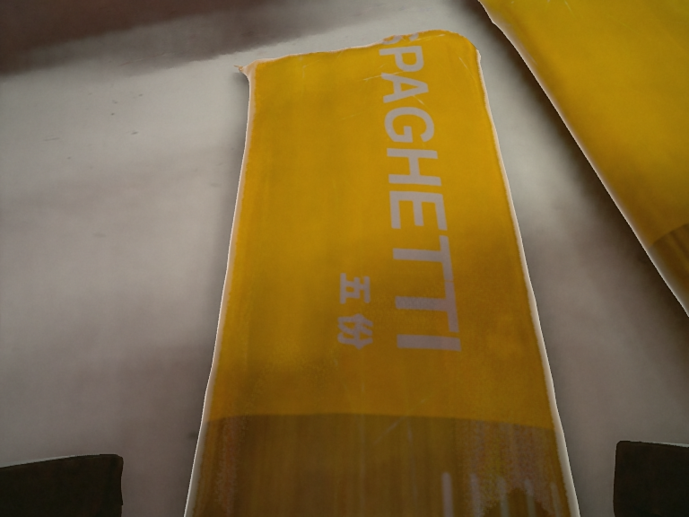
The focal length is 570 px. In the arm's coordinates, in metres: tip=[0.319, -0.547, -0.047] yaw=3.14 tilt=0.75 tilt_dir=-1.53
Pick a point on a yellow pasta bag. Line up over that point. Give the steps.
Yellow pasta bag: at (397, 233)
Going straight down, the gripper lands at: (361, 491)
Error right in the image ≈ 0.011 m
Error up in the image ≈ 0.063 m
Image right, in the arm's axes = (cos(yaw), sin(yaw)) = (cos(3.14), sin(3.14)) = (-1.000, 0.002)
Image up, in the arm's axes = (-sin(yaw), cos(yaw)) = (-0.002, -1.000)
Move = error right × image right + error up × image up = 0.011 × (-1.000, 0.002) + 0.063 × (-0.002, -1.000) = (-0.011, -0.063) m
Goal = tip + move = (0.319, -0.547) + (-0.011, -0.063) = (0.308, -0.610) m
Distance to move = √((-0.011)² + (-0.063)²) = 0.064 m
Lined up to begin with (within 0.02 m)? 0.064 ≥ 0.02, so no
